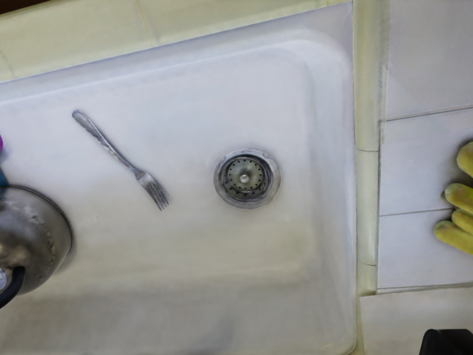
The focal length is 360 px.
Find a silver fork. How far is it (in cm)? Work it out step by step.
Position in the image: (147, 179)
Edges: (76, 109), (164, 202)
Size in pixels = sqrt((164 - 76)^2 + (202 - 109)^2) = 128 px
True size ≈ 20.5 cm
Depth = focal length * true size / size in pixels = 360 * 20.5 / 128 = 57.7 cm
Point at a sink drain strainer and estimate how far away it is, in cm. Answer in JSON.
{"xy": [245, 172], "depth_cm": 62.0}
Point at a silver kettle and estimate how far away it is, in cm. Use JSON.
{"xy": [23, 228], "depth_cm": 59.5}
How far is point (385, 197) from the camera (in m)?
0.389
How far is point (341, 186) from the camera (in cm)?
43.7
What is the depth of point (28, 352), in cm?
69.9
